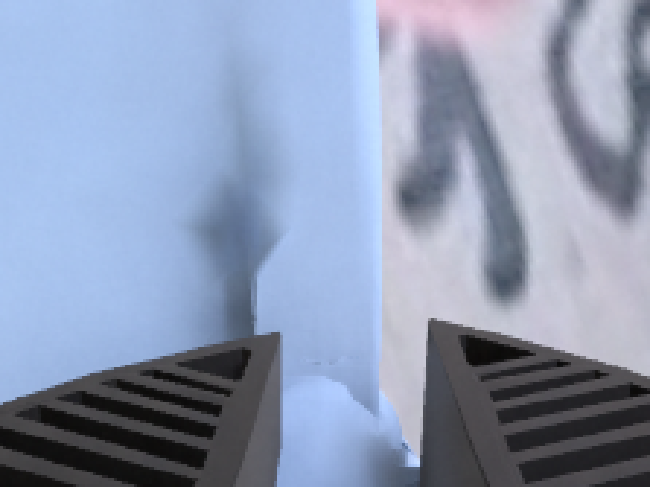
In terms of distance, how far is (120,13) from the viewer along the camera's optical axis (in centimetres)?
9.3

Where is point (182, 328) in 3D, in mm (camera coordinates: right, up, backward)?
(-12, -7, -87)

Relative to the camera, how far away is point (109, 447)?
51mm

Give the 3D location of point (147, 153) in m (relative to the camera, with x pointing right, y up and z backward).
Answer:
(-0.015, 0.008, -0.089)

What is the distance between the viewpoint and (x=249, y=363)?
0.062 metres

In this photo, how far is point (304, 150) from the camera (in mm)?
81

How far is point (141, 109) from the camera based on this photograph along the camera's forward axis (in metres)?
0.090

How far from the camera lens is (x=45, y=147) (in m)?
0.093

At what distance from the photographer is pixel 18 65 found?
0.096 meters

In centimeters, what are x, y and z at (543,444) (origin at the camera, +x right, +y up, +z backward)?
(1.1, -1.0, -5.1)

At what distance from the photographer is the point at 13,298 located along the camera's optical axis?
0.298ft

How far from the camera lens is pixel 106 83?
3.62 inches
